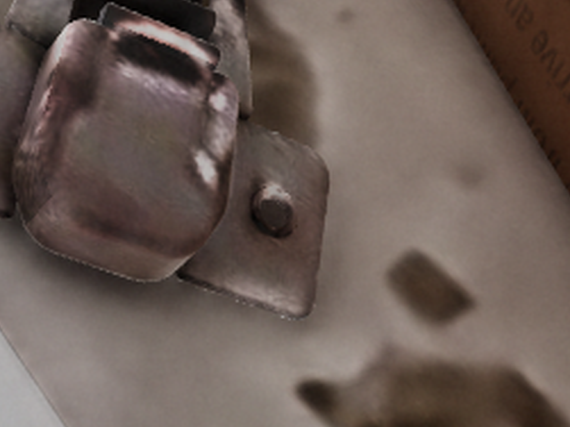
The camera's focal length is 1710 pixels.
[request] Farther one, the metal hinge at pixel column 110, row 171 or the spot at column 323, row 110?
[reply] The spot at column 323, row 110.
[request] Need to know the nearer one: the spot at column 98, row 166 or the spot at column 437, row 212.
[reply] The spot at column 98, row 166.
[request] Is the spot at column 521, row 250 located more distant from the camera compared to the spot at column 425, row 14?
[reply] No.
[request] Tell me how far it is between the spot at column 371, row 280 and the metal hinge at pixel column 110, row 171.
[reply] 5 centimeters.
